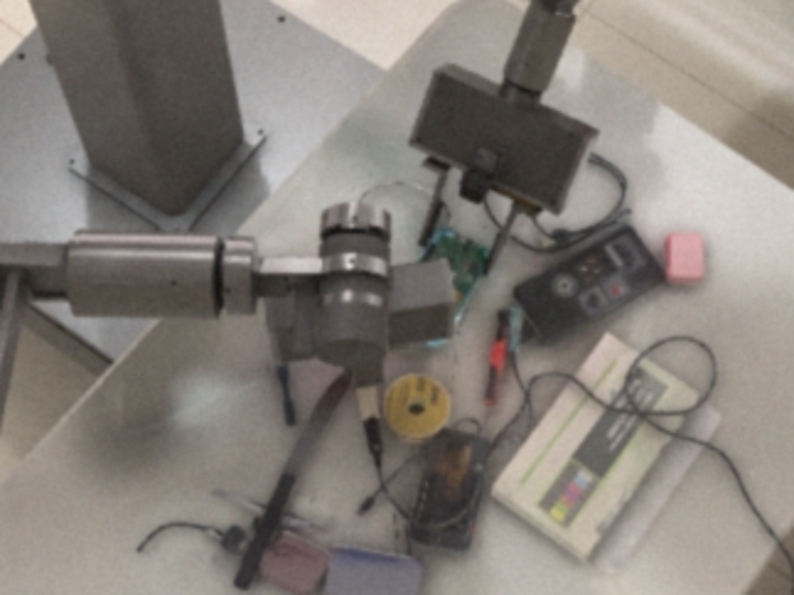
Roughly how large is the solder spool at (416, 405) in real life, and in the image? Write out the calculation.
Actual size ≈ 6.8 cm
Edges: (416, 373), (416, 445)
Size in pixels = 445 - 373 = 72 px
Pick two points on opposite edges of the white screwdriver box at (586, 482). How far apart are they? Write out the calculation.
Actual size ≈ 14.4 cm
Edges: (550, 535), (634, 413)
Size in pixels = sqrt((634 - 550)^2 + (535 - 413)^2) = 148 px
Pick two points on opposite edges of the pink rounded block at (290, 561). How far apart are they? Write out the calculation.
Actual size ≈ 5.7 cm
Edges: (268, 549), (321, 579)
Size in pixels = sqrt((321 - 268)^2 + (579 - 549)^2) = 61 px
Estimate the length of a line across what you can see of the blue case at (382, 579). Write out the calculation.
Actual size ≈ 8.4 cm
Edges: (329, 570), (420, 587)
Size in pixels = sqrt((420 - 329)^2 + (587 - 570)^2) = 93 px
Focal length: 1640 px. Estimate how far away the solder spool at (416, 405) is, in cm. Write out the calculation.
Distance = focal length * actual size / size in pixels = 1640 * 6.8 / 72 = 154.9 cm
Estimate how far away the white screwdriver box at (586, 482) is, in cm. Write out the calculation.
Distance = focal length * actual size / size in pixels = 1640 * 14.4 / 148 = 159.6 cm
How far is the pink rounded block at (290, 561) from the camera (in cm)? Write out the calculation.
Distance = focal length * actual size / size in pixels = 1640 * 5.7 / 61 = 153.2 cm
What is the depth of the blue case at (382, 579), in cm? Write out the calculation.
Distance = focal length * actual size / size in pixels = 1640 * 8.4 / 93 = 148.1 cm
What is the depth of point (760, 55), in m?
2.62
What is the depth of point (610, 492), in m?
1.52
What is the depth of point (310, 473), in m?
1.56
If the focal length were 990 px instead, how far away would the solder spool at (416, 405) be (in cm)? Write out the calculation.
Distance = focal length * actual size / size in pixels = 990 * 6.8 / 72 = 93.5 cm
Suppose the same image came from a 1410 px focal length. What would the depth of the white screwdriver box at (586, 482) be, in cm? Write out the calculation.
Distance = focal length * actual size / size in pixels = 1410 * 14.4 / 148 = 137.2 cm
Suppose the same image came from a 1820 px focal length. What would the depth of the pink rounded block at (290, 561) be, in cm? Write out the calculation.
Distance = focal length * actual size / size in pixels = 1820 * 5.7 / 61 = 170.1 cm
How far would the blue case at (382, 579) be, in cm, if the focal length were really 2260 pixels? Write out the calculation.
Distance = focal length * actual size / size in pixels = 2260 * 8.4 / 93 = 204.1 cm
